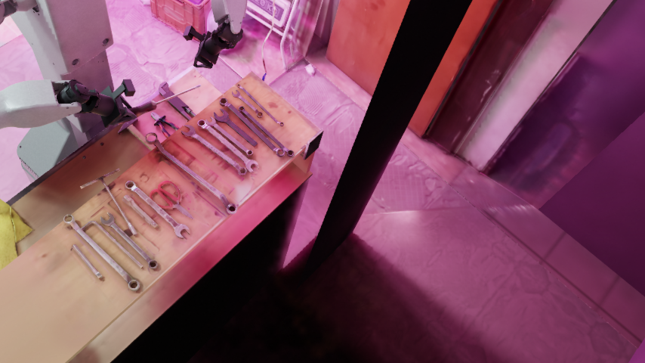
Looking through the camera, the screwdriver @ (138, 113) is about 1.95 m away.
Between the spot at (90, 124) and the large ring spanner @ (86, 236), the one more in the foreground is the large ring spanner @ (86, 236).
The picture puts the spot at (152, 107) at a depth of 1.96 m.
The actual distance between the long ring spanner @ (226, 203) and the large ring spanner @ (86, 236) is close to 0.40 m.
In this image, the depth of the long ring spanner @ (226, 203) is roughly 1.94 m.
